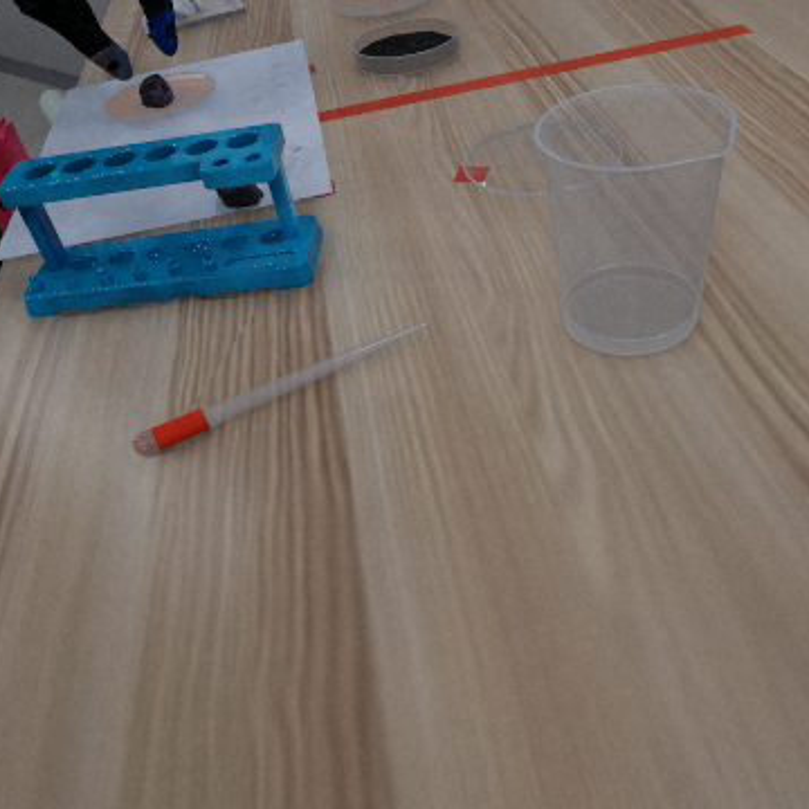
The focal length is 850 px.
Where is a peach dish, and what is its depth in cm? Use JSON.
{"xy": [192, 88], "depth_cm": 70.2}
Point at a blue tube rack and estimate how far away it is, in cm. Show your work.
Location: (248, 261)
Edge pixels: (36, 242), (294, 203)
Apparent size = sqrt((294 - 36)^2 + (242 - 203)^2) = 261 px
Physical size ≈ 14.7 cm
Distance = focal length * physical size / apparent size = 850 * 14.7 / 261 = 47.9 cm
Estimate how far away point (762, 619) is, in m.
0.271
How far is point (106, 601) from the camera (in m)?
0.316
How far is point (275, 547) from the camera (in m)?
0.323
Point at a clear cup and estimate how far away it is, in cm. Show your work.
Location: (661, 158)
Edge pixels: (635, 83), (635, 354)
Apparent size = 354 - 83 = 271 px
Physical size ≈ 11.5 cm
Distance = focal length * physical size / apparent size = 850 * 11.5 / 271 = 36.1 cm
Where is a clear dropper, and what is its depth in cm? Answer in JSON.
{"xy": [156, 434], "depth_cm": 36.8}
